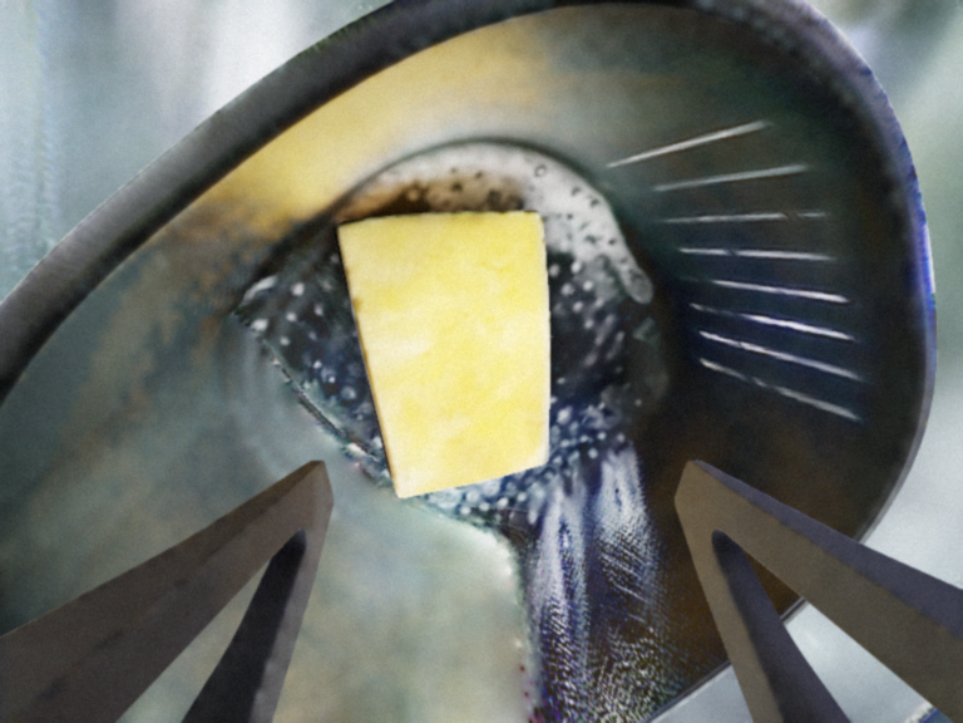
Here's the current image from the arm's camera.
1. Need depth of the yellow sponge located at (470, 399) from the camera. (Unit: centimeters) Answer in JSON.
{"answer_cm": 15.7}
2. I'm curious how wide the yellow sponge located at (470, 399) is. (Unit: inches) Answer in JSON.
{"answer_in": 3.0}
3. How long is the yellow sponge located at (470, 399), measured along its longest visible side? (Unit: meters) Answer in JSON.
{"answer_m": 0.112}
